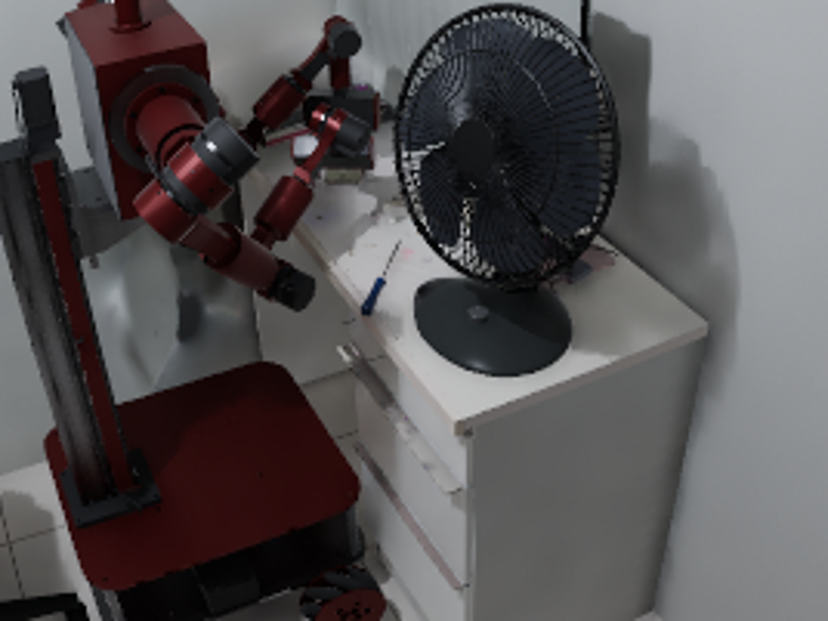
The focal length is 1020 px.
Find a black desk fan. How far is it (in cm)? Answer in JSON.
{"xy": [505, 88], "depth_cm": 143.4}
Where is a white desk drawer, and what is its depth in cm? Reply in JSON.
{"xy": [390, 511], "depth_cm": 203.0}
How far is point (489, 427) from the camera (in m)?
1.57
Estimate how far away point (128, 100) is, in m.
1.46
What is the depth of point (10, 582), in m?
2.19
